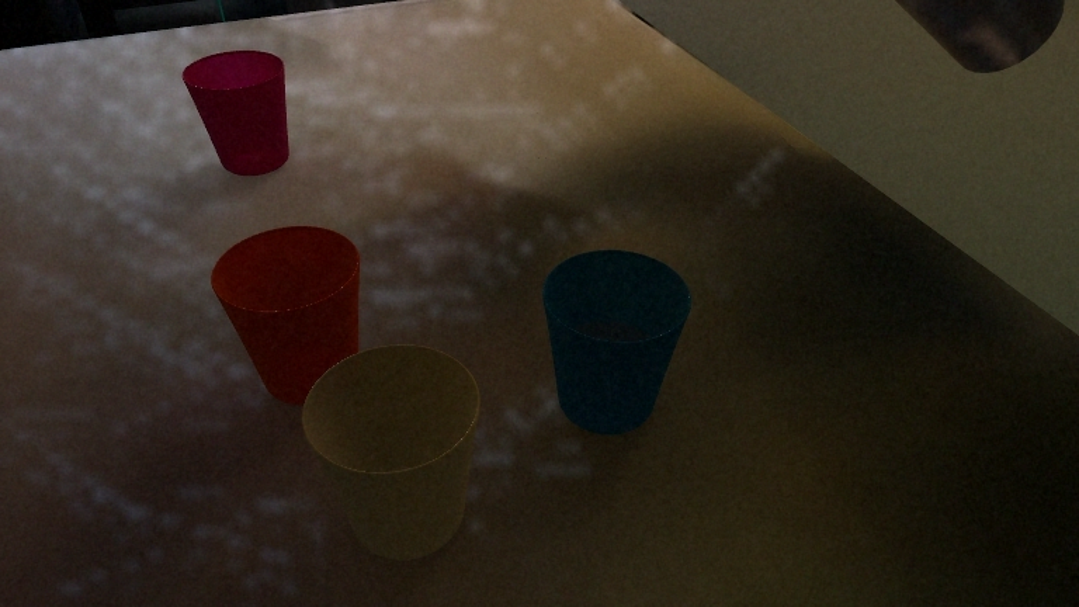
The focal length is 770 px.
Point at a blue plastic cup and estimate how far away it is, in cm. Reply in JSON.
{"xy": [620, 295], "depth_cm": 45.8}
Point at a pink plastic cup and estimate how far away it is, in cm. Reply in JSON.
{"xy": [256, 120], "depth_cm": 62.5}
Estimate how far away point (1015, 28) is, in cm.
60.9
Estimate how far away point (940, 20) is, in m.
0.615
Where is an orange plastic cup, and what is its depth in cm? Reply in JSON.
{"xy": [287, 307], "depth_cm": 48.1}
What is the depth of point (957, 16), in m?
0.606
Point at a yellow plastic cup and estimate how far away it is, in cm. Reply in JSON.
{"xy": [394, 444], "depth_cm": 41.1}
